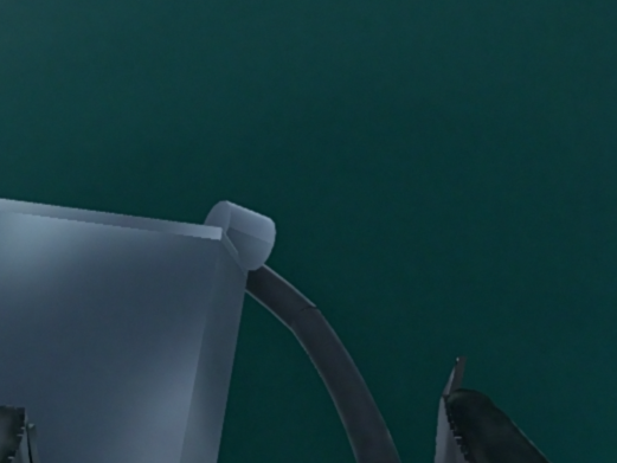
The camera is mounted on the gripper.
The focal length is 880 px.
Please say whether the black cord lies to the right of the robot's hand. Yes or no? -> yes
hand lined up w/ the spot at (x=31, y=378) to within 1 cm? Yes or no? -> no
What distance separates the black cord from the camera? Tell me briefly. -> Somewhere near 11.0 cm.
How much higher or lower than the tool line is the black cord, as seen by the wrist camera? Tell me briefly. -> 1.9 cm down in the tool frame.
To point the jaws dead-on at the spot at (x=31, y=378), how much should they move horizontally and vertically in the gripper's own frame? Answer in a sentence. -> Move 2.7 cm left and 1.4 cm down.
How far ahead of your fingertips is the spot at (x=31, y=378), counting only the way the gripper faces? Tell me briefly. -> 2.3 cm from the fingertips.
